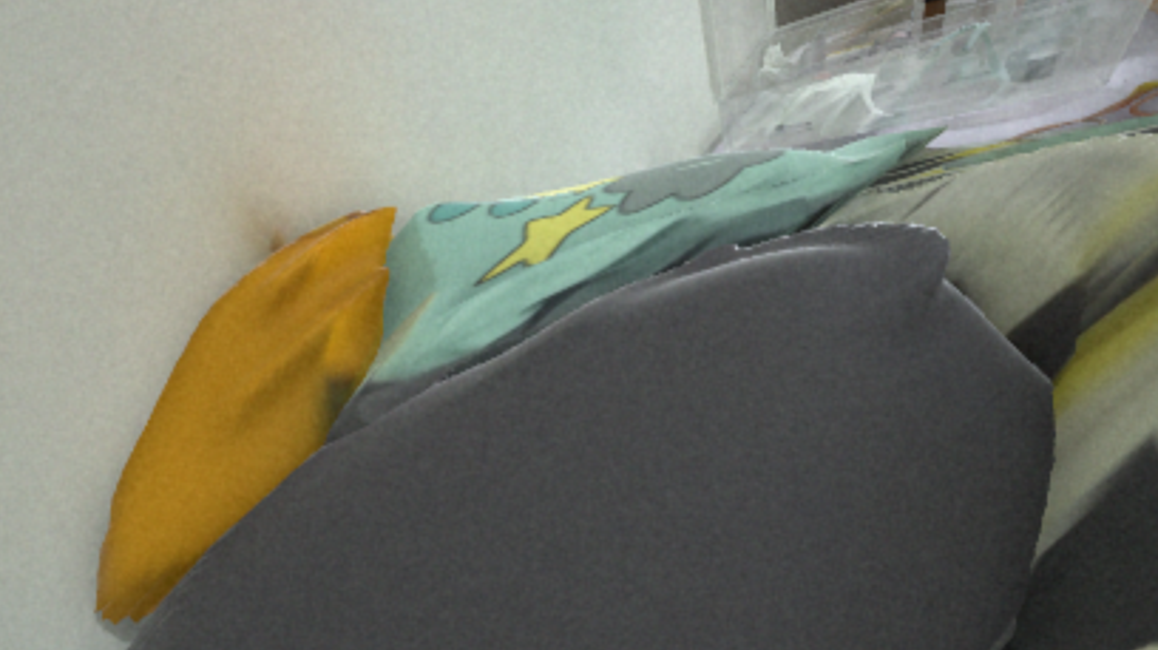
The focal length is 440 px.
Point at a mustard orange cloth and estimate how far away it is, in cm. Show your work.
Position in the image: (313, 356)
Endpoints: (113, 622), (366, 213)
Size in the image = √((366 − 113)² + (622 − 213)²) = 481 px
True size ≈ 18.0 cm
Depth = focal length × true size ÷ size in the image = 440 × 18.0 ÷ 481 = 16.5 cm
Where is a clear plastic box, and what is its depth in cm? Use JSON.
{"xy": [1054, 1], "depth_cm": 30.8}
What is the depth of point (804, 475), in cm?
8.5
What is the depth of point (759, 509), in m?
0.085
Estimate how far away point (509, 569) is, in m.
0.096
